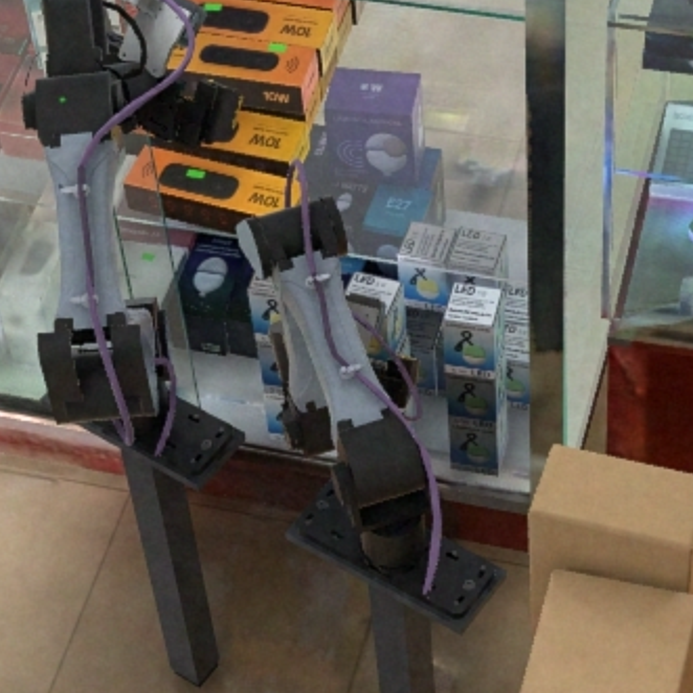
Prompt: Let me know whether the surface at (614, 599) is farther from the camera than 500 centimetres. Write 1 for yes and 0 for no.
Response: 0

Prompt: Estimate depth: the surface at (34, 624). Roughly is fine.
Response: 292 centimetres

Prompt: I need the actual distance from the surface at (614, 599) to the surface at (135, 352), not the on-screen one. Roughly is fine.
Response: 47 centimetres

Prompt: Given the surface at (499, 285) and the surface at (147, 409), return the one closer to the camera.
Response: The surface at (147, 409)

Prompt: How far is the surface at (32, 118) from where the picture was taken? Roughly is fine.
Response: 214 centimetres

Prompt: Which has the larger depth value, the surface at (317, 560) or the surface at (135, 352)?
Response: The surface at (317, 560)

